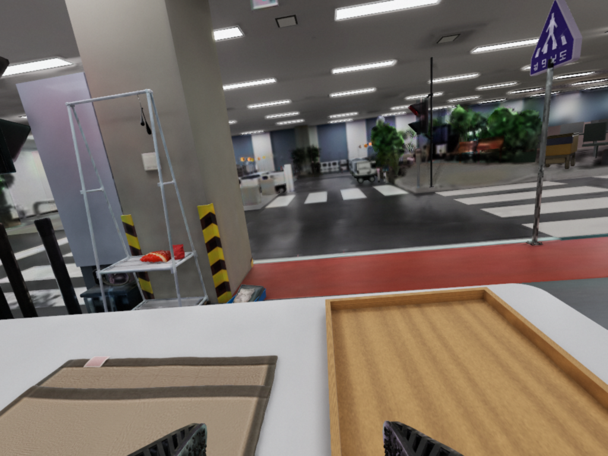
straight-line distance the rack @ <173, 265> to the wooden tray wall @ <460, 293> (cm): 175.7
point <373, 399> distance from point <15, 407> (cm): 43.5
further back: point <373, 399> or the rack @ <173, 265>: rack @ <173, 265>
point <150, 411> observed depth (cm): 31.9
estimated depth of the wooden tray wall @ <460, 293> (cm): 45.3
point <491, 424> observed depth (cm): 25.8
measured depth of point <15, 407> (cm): 35.0
